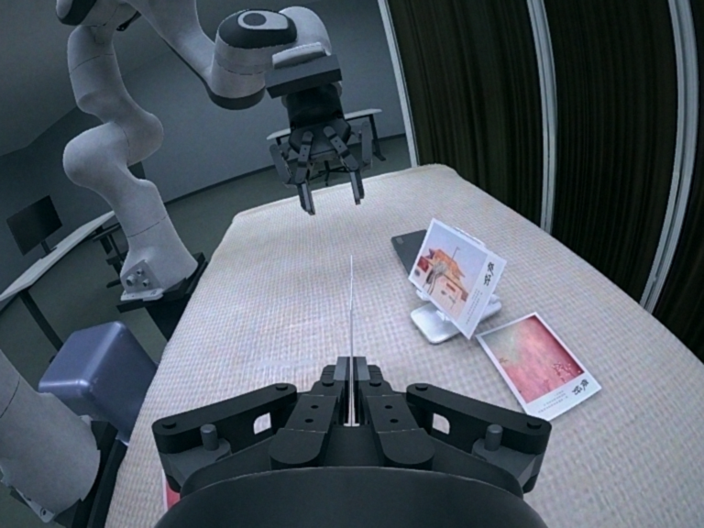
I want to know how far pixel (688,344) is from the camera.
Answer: About 18.3 inches from the camera.
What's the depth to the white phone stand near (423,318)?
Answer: 15.1 inches.
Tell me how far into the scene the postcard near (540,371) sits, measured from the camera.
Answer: Estimated at 10.8 inches.
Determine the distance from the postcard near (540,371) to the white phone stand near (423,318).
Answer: Best guess: 6.3 inches.
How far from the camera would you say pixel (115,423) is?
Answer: Approximately 16.0 inches.
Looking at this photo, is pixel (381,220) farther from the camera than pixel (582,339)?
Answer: Yes
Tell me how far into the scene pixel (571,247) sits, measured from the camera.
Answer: It's roughly 37.9 inches from the lens.
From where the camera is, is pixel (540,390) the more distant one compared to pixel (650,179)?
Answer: No
